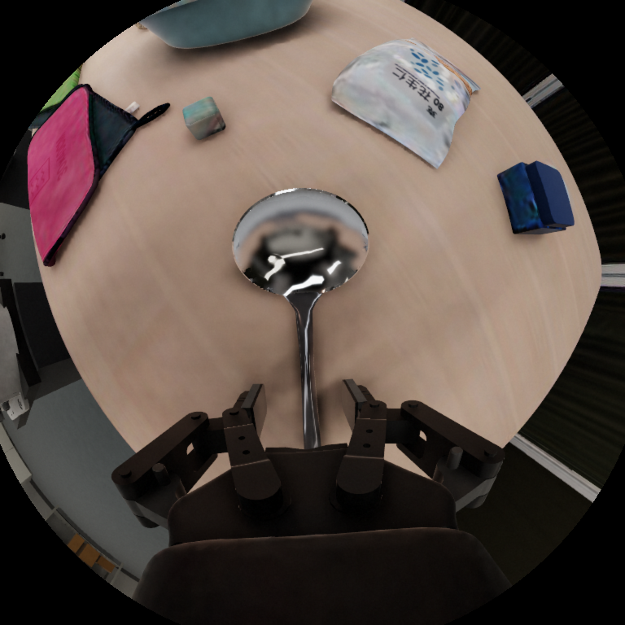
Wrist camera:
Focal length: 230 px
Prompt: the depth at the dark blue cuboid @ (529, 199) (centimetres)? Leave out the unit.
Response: 12.3

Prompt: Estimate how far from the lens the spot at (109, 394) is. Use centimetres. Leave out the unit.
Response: 14.9

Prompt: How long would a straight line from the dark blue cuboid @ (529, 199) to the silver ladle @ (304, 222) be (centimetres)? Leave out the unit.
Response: 19.9

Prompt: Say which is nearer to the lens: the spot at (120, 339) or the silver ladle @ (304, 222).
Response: silver ladle @ (304, 222)

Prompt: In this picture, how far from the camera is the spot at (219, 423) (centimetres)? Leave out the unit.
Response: 9.8

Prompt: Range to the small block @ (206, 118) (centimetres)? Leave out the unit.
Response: 11.4

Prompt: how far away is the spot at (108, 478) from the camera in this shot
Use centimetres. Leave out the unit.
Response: 88.0

